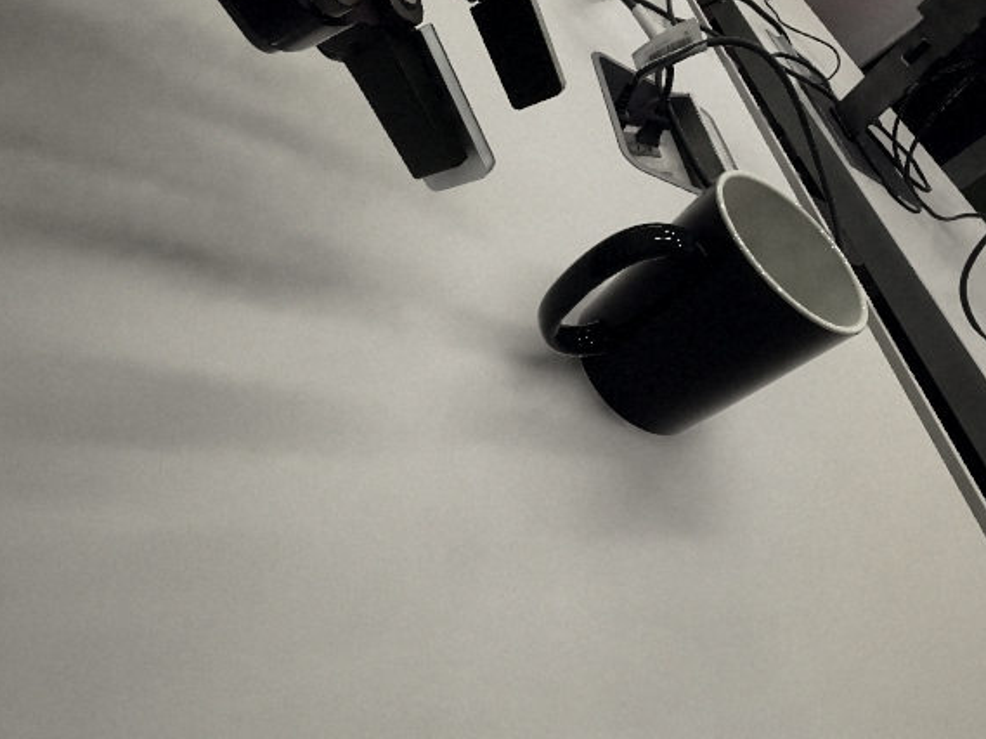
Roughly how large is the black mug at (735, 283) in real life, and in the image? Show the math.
Physical size ≈ 12.5 cm
Edges: (584, 370), (826, 232)
Size in the image = √((826 - 584)² + (370 - 232)²) = 279 px
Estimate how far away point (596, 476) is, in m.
0.22
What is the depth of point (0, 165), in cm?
16.3
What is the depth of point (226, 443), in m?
0.15
